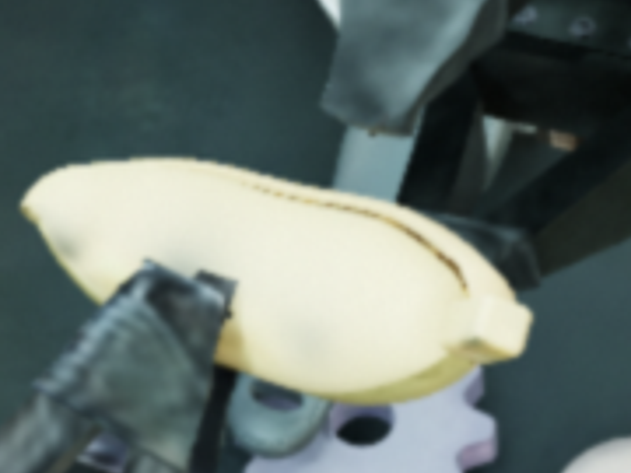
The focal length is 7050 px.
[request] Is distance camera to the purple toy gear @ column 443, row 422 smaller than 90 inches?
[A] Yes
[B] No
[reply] A
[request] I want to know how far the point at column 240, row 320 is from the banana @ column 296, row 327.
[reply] 0.4 inches
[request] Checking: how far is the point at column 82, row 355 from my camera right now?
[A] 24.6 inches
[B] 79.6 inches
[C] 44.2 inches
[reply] C
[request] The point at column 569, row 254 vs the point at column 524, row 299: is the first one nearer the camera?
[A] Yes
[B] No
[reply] A
